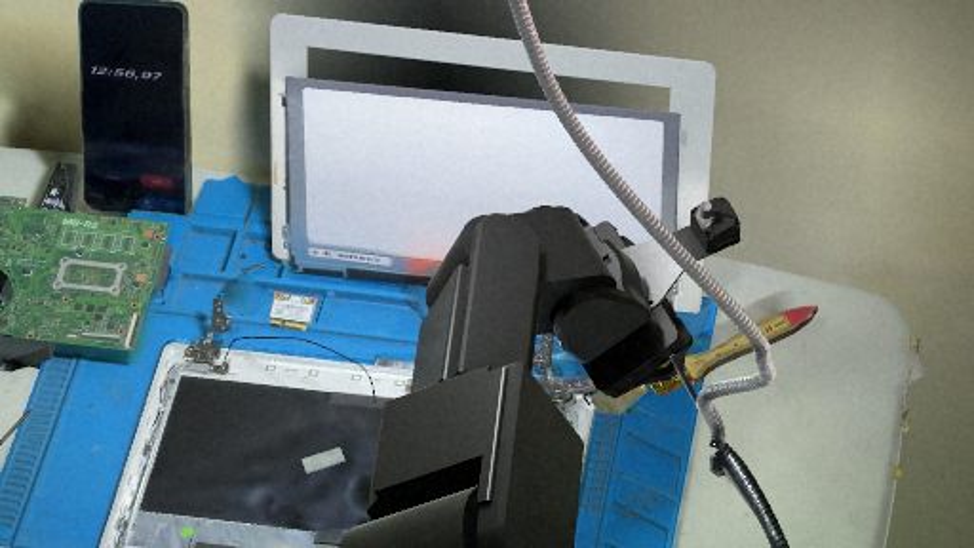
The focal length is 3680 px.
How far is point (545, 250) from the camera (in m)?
2.300
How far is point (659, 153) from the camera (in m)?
2.490
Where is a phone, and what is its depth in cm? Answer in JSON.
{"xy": [158, 172], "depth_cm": 262.5}
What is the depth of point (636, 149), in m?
2.491
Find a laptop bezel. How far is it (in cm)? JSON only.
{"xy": [476, 52], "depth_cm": 247.8}
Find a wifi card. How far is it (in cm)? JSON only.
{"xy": [280, 309], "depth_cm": 257.3}
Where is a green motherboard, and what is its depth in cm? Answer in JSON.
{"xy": [90, 288], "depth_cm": 256.6}
